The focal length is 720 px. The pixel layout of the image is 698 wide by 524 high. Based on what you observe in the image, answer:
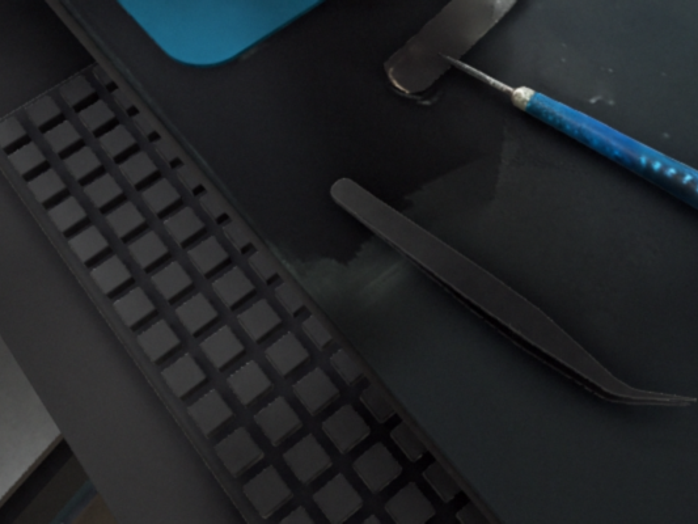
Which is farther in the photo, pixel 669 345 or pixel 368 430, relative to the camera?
pixel 368 430

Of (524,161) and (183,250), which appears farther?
(183,250)

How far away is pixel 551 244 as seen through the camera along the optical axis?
218 mm

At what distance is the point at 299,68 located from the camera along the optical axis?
0.247m

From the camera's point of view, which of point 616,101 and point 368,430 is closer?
point 616,101

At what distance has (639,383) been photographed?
0.658 ft

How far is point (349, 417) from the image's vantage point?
0.282 metres

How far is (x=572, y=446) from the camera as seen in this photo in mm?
194

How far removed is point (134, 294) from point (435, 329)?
0.151 meters

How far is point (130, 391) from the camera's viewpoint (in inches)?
12.17

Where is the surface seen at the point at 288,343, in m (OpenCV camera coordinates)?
(-0.025, 0.033, 0.295)

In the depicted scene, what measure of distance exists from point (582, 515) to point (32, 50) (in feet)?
1.161

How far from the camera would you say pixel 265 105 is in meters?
0.240

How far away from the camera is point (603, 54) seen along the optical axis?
247mm

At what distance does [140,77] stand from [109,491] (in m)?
0.165

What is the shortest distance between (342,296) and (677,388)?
0.313 ft

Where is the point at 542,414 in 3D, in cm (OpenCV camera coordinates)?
(5.2, 4.1, 19.7)
